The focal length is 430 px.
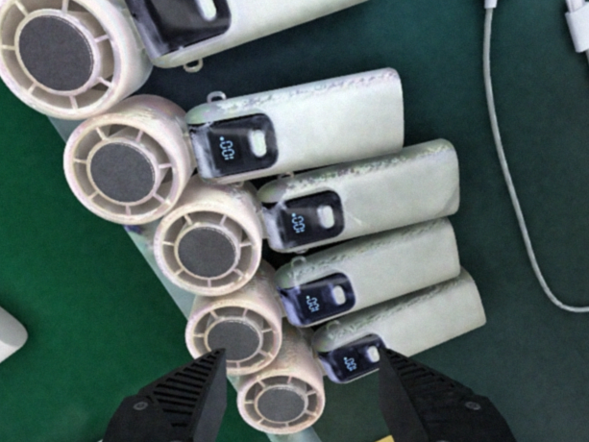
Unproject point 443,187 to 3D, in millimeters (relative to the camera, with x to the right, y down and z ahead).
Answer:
(81, -18, 232)

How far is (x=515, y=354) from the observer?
32.0 centimetres

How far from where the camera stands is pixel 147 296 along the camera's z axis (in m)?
0.31

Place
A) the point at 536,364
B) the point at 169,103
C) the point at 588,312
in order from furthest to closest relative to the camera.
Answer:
the point at 536,364, the point at 588,312, the point at 169,103

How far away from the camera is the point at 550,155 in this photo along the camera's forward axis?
0.25 metres

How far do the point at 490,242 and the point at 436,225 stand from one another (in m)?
0.06

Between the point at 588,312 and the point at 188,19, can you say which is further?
the point at 588,312

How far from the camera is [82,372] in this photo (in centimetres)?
33.9

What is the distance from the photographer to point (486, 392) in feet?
1.10

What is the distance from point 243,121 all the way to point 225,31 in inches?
1.59

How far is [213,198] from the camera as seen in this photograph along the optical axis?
0.21 meters

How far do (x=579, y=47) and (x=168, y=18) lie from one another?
0.21m

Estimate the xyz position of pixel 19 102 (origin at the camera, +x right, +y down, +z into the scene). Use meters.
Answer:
(-0.160, -0.069, 0.248)

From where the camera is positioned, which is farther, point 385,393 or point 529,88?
point 529,88

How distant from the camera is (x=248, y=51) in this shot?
228mm

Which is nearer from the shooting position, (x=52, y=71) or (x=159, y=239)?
(x=52, y=71)

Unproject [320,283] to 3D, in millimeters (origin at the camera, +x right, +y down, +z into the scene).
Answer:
(15, 36, 246)

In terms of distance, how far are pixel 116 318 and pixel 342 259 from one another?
0.18 meters

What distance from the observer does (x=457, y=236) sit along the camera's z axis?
27.7 centimetres

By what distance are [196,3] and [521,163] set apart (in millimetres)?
200

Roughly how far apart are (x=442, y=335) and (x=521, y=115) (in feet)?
0.46

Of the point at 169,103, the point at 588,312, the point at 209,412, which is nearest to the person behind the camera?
the point at 209,412

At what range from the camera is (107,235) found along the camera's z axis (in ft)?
0.94
